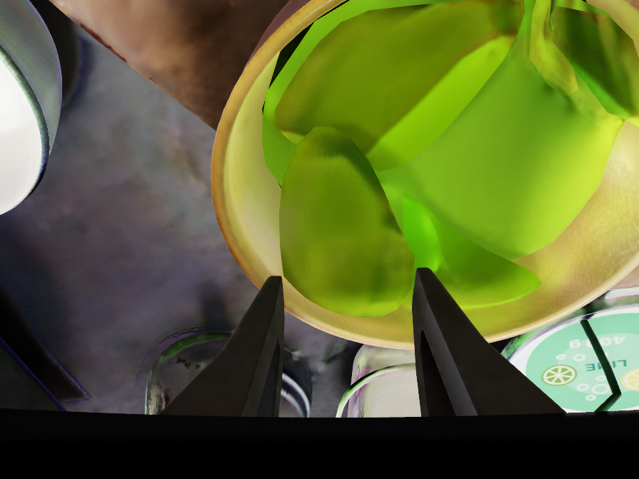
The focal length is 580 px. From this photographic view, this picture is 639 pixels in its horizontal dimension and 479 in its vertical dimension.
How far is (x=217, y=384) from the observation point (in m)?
0.100

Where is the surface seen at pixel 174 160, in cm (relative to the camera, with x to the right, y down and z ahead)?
(-7.4, -4.0, 29.7)

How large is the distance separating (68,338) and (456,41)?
1.179 feet

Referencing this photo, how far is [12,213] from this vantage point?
32.3 centimetres

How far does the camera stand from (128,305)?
1.233ft

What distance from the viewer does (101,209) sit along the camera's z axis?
12.62 inches

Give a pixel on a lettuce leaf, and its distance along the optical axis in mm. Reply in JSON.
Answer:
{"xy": [328, 265], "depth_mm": 160}

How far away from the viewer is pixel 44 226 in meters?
0.330

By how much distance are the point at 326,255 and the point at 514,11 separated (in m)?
0.075

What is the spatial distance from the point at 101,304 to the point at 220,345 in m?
0.081

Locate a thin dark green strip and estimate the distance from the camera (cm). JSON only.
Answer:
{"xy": [612, 386], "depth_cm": 24.2}

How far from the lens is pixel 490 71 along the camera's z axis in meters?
0.129

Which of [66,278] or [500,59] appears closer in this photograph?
[500,59]

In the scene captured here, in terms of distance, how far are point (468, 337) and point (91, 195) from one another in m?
0.259

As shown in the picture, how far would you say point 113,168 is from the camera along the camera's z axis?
301mm

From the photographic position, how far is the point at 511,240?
166 mm

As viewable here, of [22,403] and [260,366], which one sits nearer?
[260,366]

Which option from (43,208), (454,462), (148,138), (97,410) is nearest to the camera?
(454,462)

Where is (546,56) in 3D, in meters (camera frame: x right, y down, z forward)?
(0.051, -0.041, 0.127)
